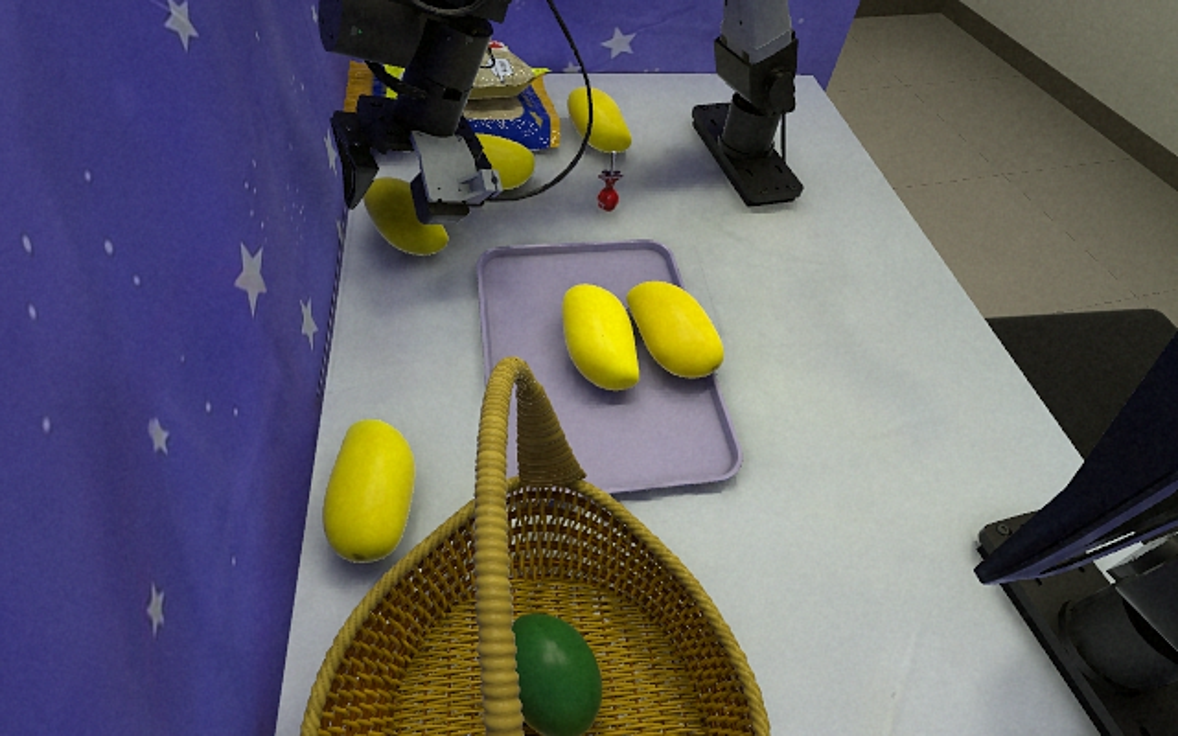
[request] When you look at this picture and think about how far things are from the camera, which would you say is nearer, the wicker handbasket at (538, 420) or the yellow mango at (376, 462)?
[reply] wicker handbasket
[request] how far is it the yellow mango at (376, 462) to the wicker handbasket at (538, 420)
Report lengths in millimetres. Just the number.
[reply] 155
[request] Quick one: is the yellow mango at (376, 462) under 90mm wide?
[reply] Yes.
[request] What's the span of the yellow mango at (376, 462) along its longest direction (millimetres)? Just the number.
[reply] 103
